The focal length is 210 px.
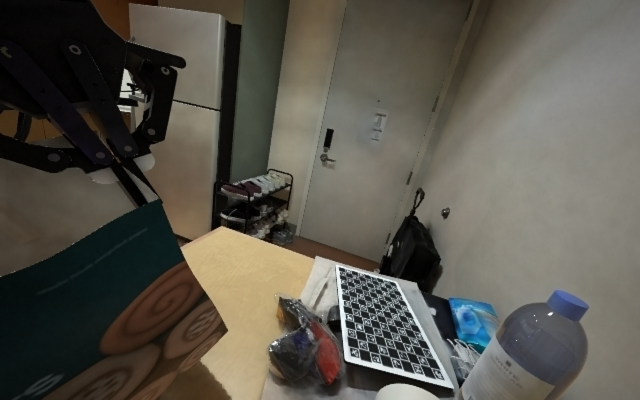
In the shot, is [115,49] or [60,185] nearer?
[115,49]

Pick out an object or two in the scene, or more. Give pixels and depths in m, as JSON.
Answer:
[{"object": "clear bottle", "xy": [517, 362], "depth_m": 0.280}]

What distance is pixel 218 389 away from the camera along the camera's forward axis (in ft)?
1.056

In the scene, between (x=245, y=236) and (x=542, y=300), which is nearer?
(x=542, y=300)

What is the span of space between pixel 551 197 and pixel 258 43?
1.937 m

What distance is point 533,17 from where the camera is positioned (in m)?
0.868

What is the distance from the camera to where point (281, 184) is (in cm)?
205.9

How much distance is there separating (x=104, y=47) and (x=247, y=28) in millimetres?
1777

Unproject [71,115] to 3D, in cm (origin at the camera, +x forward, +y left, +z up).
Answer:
(12.3, 14.5, 4.9)

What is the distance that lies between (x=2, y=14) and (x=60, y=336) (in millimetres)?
171

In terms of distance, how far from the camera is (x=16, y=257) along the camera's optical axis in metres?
0.172

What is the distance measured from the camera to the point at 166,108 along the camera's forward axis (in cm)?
16.0

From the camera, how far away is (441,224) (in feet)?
3.893

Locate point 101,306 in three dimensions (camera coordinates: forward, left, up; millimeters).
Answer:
(126, 130, -64)

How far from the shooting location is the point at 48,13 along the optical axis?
0.117 metres

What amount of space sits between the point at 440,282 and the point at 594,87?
2.700 feet

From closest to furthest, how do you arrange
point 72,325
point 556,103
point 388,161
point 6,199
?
point 72,325
point 6,199
point 556,103
point 388,161

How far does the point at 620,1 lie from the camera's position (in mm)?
504
